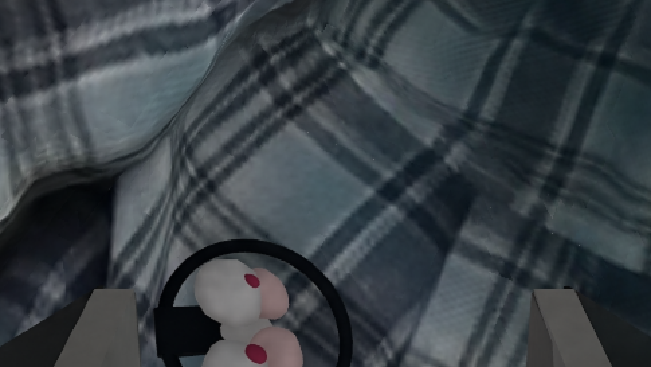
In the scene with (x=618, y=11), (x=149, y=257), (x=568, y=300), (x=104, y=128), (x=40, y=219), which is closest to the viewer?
(x=568, y=300)

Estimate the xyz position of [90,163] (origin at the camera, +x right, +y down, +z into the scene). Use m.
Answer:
(-0.045, -0.004, 0.197)

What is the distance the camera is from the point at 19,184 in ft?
0.632

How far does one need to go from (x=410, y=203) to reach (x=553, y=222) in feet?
0.123

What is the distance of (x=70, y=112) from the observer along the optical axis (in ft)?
0.613

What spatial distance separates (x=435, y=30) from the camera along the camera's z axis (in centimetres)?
29.6

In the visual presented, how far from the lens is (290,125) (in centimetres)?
27.9

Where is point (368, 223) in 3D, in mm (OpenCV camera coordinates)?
(11, 10, 265)

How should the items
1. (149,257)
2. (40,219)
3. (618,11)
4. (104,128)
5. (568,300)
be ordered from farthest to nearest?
(618,11) > (149,257) > (40,219) > (104,128) > (568,300)

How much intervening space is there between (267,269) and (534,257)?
6.8 cm

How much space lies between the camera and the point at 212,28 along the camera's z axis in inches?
7.36

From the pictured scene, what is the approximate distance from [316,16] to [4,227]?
0.398ft

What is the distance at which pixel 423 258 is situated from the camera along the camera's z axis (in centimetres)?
26.1

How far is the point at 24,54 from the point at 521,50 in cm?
15.3

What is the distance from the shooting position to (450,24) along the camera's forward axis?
0.298 metres

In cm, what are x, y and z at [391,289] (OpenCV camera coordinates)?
(1.6, 2.6, 25.7)

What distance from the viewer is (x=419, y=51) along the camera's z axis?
0.292 m

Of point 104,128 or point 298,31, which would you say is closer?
point 104,128

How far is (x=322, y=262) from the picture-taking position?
0.853 feet

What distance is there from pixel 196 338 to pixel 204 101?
56 mm

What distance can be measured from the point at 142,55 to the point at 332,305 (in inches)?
3.60

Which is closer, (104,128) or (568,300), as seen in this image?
(568,300)
